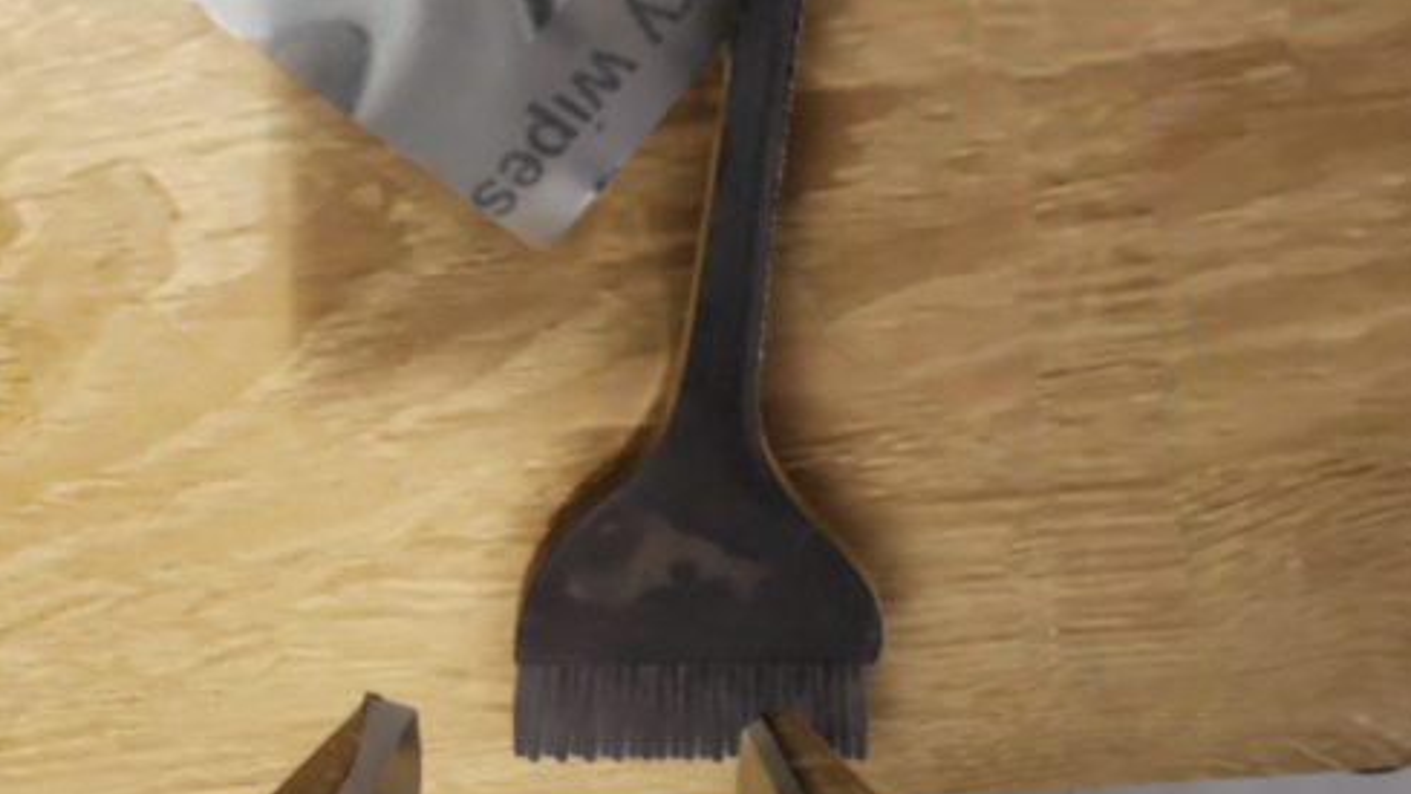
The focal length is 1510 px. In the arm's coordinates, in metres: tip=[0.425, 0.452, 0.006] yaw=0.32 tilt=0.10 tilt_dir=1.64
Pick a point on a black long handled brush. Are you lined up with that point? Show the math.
Black long handled brush: pixel (705, 524)
Going straight down, the gripper lands at: (560, 291)
Offset right in the image: about 0.020 m
Offset up in the image: about -0.033 m
Image right, in the arm's axes = (cos(yaw), sin(yaw)) = (cos(0.32), sin(0.32)) = (0.949, 0.315)
Image up, in the arm's axes = (-sin(yaw), cos(yaw)) = (-0.315, 0.949)
Move = offset right * image right + offset up * image up = 0.020 * (0.949, 0.315) + (-0.033) * (-0.315, 0.949) = (0.029, -0.025) m
Target = tip + move = (0.425, 0.452) + (0.029, -0.025) = (0.454, 0.427) m
Distance to move = sqrt(0.029^2 + (-0.025)^2) = 0.038 m
Lined up (within 0.02 m)? 0.038 >= 0.02, so no
